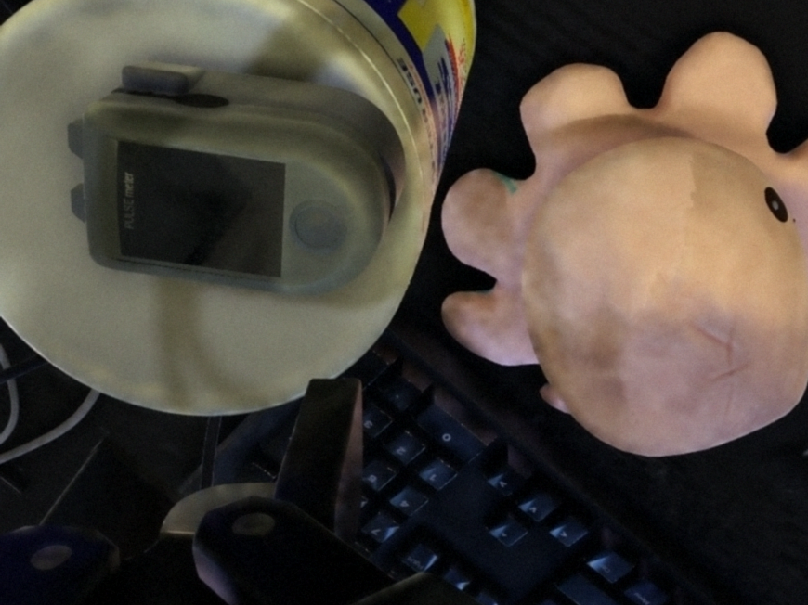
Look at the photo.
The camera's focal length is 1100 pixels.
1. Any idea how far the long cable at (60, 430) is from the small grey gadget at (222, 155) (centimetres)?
approximately 37.2 cm
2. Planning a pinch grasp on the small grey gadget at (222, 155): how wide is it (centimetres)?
approximately 6.0 cm
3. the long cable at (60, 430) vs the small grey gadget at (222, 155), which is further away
the long cable
